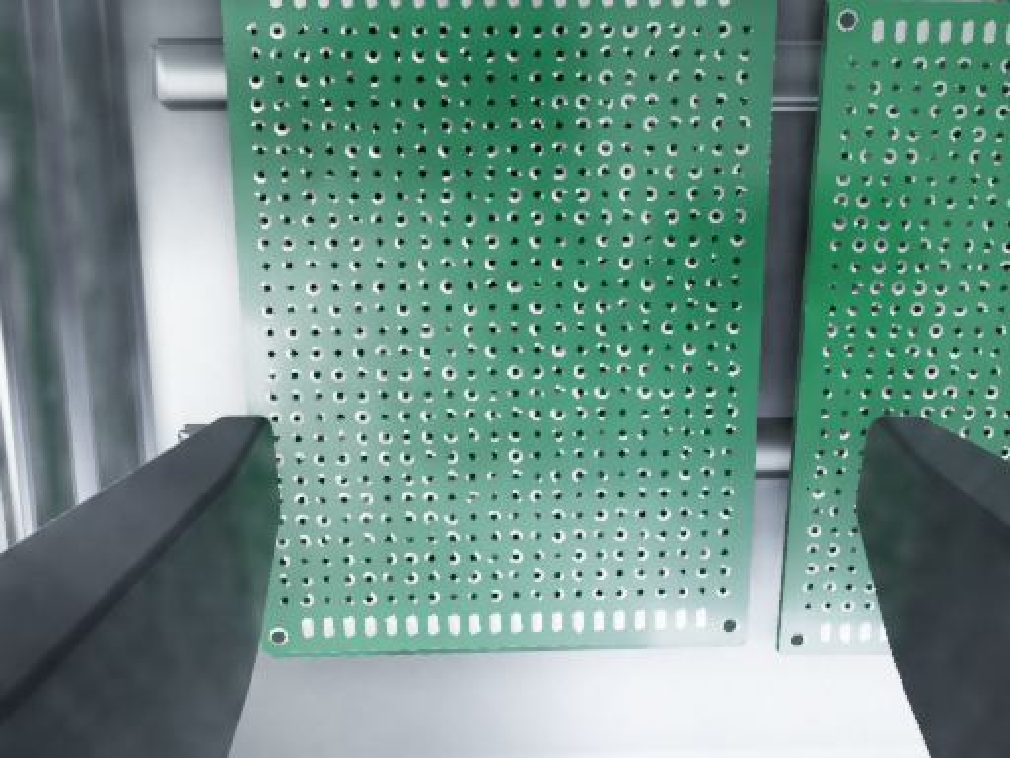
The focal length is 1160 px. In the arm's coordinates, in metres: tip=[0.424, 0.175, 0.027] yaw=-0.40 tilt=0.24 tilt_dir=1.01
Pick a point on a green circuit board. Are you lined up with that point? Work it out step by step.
Green circuit board: at (328, 610)
Spot straight below the gripper: (543, 381)
Offset right in the image ≈ -0.026 m
Offset up in the image ≈ -0.028 m
Image right, in the arm's axes = (cos(yaw), sin(yaw)) = (cos(-0.40), sin(-0.40)) = (0.921, -0.389)
Image up, in the arm's axes = (-sin(yaw), cos(yaw)) = (0.389, 0.921)
Move = offset right × image right + offset up × image up = -0.026 × (0.921, -0.389) + (-0.028) × (0.389, 0.921) = (-0.035, -0.016) m
Target = tip + move = (0.424, 0.175) + (-0.035, -0.016) = (0.389, 0.159) m
Length of the move = √((-0.035)² + (-0.016)²) = 0.038 m
Lined up (within 0.02 m)? 0.038 ≥ 0.02, so no
